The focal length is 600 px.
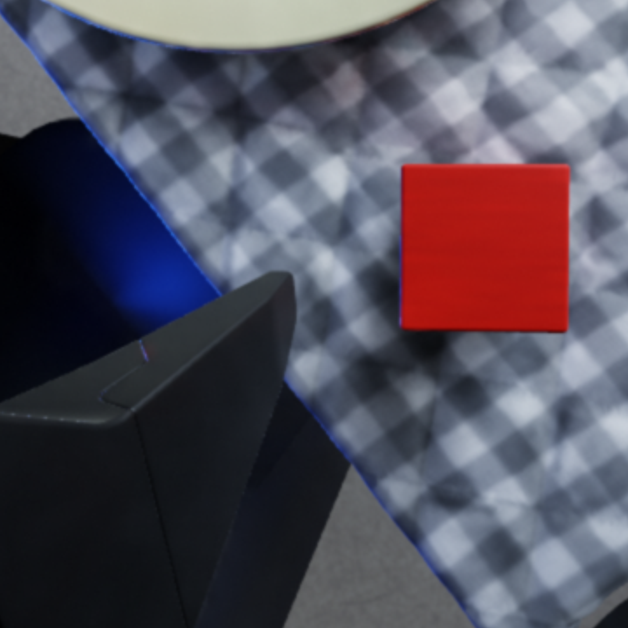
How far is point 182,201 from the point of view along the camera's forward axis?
0.588 ft

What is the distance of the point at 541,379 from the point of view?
16.6 cm

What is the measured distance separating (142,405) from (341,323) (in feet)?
0.357

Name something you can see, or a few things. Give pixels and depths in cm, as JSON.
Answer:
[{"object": "red block", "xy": [450, 213], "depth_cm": 11.0}]

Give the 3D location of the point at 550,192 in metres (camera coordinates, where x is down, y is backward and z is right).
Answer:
(-0.023, -0.105, 0.044)

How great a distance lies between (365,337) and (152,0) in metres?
0.106

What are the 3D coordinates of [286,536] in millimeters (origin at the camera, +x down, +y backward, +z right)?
(124, -371, -11)

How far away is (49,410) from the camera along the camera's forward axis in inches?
2.73

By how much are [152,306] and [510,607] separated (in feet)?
2.082

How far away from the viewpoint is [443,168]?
109mm

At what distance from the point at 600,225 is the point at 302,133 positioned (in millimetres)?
88

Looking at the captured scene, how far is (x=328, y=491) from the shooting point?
1.717ft

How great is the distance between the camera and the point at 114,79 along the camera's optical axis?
0.179 m

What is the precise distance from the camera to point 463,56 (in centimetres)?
15.7

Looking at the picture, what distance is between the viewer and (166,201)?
180mm
